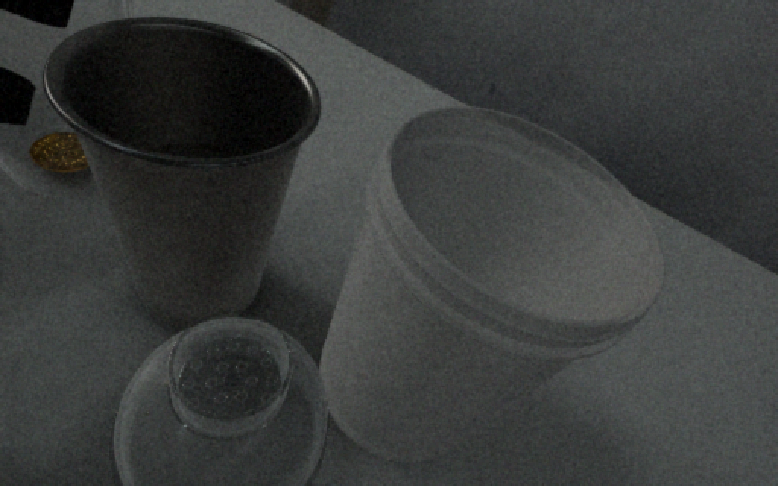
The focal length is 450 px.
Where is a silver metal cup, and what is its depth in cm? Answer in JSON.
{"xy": [149, 135], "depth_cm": 20.7}
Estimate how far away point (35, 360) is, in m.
0.20
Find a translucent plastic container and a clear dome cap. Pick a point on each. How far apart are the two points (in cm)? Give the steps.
Translucent plastic container: at (515, 205), depth ≈ 20.4 cm
Clear dome cap: at (295, 421), depth ≈ 16.6 cm
Difference in the image plane ≈ 12.3 cm
Depth difference = 20.4 - 16.6 = 3.8 cm
Distance = √(difference in the image plane² + depth difference²) = √(12.3² + 3.8²) = 12.9 cm
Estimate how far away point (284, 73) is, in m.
0.19
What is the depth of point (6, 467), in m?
0.18
